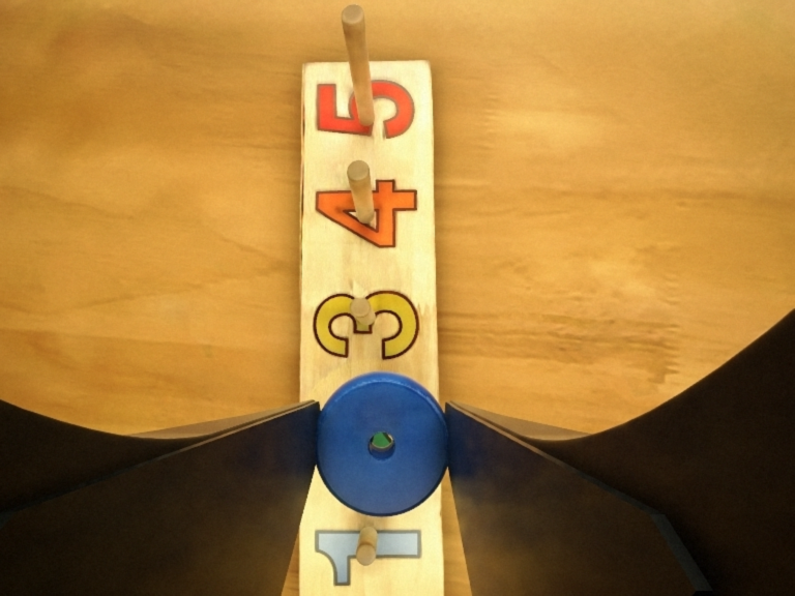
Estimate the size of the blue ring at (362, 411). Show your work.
Actual size ≈ 3.8 cm
Edges: (381, 371), (381, 517)
Apparent size = 517 - 371 = 146 px
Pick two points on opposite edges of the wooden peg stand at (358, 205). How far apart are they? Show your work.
Actual size ≈ 5.4 cm
Edges: (300, 207), (433, 204)
Apparent size = √((433 - 300)² + (207 - 204)²) = 133 px
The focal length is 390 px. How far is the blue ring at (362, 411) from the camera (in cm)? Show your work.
Distance = focal length × actual size / apparent size = 390 × 3.8 / 146 = 10.2 cm
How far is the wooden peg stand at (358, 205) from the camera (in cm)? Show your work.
Distance = focal length × actual size / apparent size = 390 × 5.4 / 133 = 15.8 cm
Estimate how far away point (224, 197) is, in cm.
17.3
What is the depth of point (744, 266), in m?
0.166
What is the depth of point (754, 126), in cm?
17.3
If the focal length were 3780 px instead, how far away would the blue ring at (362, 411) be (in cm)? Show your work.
Distance = focal length × actual size / apparent size = 3780 × 3.8 / 146 = 98.4 cm
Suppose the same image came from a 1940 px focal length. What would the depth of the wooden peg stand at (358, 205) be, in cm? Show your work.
Distance = focal length × actual size / apparent size = 1940 × 5.4 / 133 = 78.8 cm
